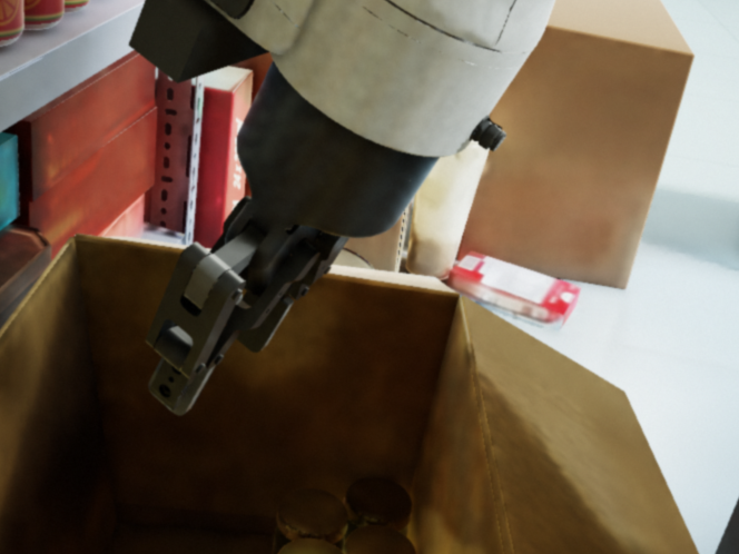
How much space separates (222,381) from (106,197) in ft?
0.89

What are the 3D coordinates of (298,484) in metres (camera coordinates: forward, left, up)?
(0.713, 0.054, -0.158)

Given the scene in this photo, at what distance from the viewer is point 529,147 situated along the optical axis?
3.884ft

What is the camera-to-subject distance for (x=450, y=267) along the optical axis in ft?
3.97

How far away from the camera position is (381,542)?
648mm

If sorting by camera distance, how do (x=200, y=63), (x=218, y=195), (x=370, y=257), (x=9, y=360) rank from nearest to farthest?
(x=200, y=63) → (x=9, y=360) → (x=218, y=195) → (x=370, y=257)

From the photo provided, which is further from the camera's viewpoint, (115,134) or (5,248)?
(115,134)

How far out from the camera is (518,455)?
0.49 metres

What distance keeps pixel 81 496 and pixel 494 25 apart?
476mm

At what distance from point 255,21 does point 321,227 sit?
8.0 cm

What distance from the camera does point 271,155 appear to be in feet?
1.14

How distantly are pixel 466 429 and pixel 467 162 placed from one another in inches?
24.96

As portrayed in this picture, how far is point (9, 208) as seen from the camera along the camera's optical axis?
2.202 feet

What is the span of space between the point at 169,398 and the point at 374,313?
0.800 ft

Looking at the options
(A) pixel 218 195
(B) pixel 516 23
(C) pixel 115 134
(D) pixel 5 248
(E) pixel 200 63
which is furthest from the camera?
(A) pixel 218 195

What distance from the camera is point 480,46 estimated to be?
309 mm

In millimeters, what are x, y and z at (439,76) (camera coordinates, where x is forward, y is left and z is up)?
(312, -23, 66)

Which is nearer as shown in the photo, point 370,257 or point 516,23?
point 516,23

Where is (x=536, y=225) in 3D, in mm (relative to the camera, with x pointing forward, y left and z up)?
(1229, -215, 67)

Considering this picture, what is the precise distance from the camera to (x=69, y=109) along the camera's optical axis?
0.73 m

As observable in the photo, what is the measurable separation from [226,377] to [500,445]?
0.24m

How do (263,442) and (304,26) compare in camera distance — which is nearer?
(304,26)

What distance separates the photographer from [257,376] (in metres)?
0.66
